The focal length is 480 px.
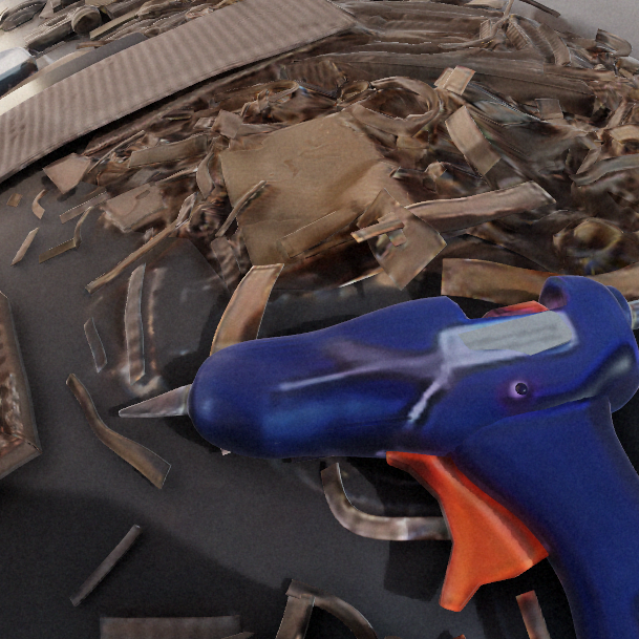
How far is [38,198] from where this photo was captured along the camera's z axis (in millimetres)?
187

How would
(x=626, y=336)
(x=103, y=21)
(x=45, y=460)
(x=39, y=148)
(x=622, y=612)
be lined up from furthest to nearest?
(x=103, y=21) → (x=39, y=148) → (x=45, y=460) → (x=626, y=336) → (x=622, y=612)

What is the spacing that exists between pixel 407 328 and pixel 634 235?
0.10 metres

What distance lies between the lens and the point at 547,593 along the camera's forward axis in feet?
0.28

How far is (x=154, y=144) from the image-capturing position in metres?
0.20

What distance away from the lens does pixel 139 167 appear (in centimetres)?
19.7

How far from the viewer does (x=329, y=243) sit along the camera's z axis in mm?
148

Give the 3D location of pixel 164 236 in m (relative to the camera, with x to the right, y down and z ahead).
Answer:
(-0.054, -0.029, 0.158)

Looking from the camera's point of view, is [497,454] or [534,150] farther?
[534,150]

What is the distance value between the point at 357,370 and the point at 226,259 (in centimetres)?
7.5

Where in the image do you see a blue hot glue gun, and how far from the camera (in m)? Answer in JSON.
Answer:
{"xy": [637, 595], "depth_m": 0.061}

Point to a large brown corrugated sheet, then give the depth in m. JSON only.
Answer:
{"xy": [103, 90], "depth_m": 0.219}

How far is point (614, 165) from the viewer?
0.14 metres

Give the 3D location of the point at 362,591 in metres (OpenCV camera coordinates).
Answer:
(0.008, 0.058, 0.090)

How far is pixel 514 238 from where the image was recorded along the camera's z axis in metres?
0.15

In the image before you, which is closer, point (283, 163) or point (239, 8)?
point (283, 163)

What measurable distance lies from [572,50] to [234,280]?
0.909ft

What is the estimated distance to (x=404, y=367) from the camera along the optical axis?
9.3 centimetres

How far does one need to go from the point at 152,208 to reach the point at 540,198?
0.14 m
